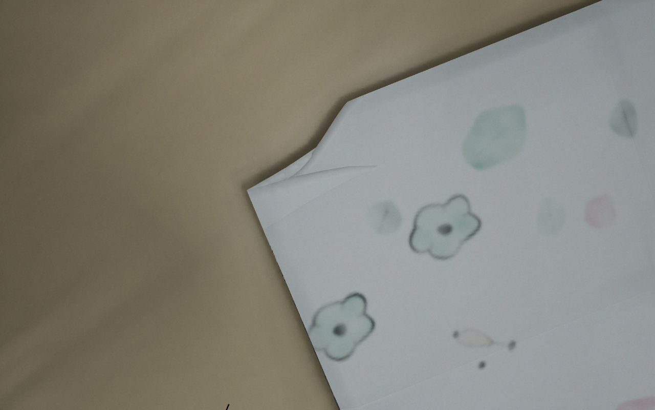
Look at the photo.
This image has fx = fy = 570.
[request] What's the depth of the point at 549,306 in this frame? Use meters.
[reply] It's roughly 0.149 metres from the lens.
[request] i need the depth for the point at 626,338
Use meters.
[reply] The camera is 0.152 metres from the point at 626,338.
[request] Less than 0.32 metres from the camera: is that where the point at 559,66 is?
[reply] yes
[request] Estimate the camera's range to the point at 588,339. Use meters.
[reply] The depth is 0.151 metres.
[request] What distance is the point at 487,376 from the camera at? Use meters.
[reply] It's roughly 0.151 metres from the lens.
[request] What's the z-distance of the point at 428,152 from the camera? Use meters.
[reply] I'd estimate 0.142 metres.
[request] How far is the point at 587,315 from me, looking through this camera? Use meters.
[reply] Close to 0.150 metres.
